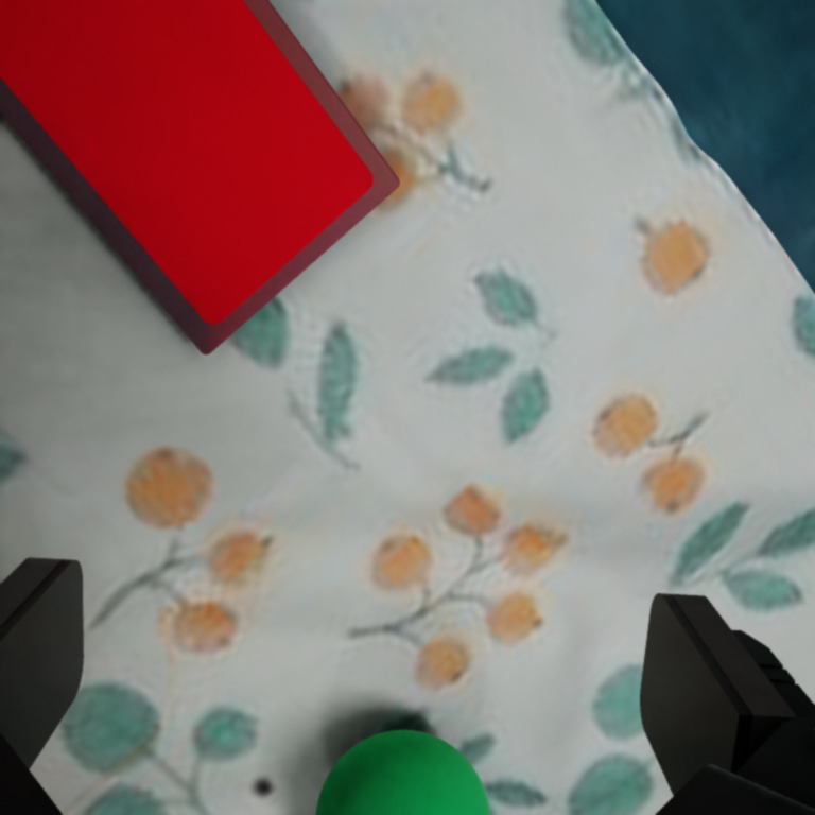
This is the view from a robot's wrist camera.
Prompt: You're looking through the wrist camera. How would you move to aim straight at the spot at x=189, y=194? [millimeters] Use signs: + is right and up.
Response: -59, 65

Prompt: You're looking through the wrist camera. How would you move to aim straight at the spot at x=560, y=802? [millimeters] Use signs: + is right and up.
Response: 67, -165

Prompt: The spot at x=560, y=802 — how far ahead of the fingertips along the approach axis? [millimeters]
Response: 189

Prompt: How far is the fingertip position from the spot at x=657, y=441? [millimeters]
Response: 219

